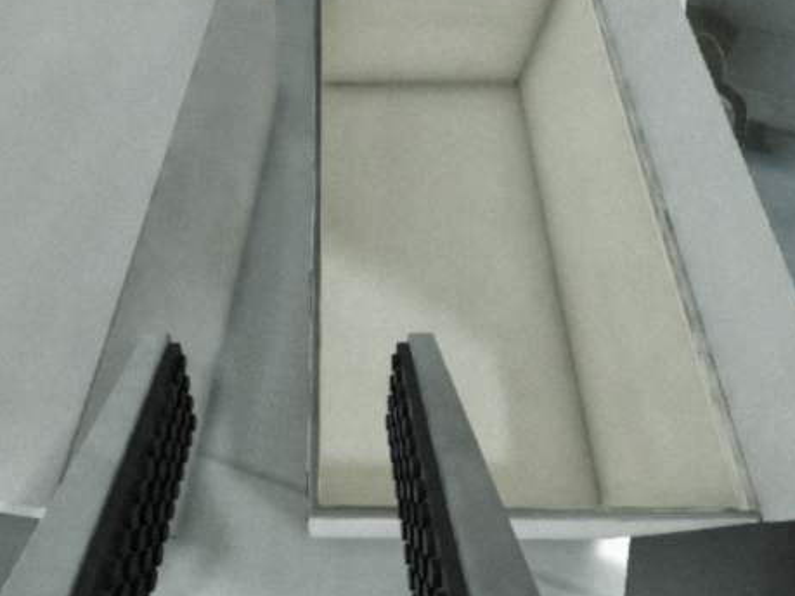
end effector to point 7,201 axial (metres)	0.058
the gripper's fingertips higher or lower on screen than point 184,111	lower
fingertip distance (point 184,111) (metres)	0.100
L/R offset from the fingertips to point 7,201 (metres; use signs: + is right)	-0.076
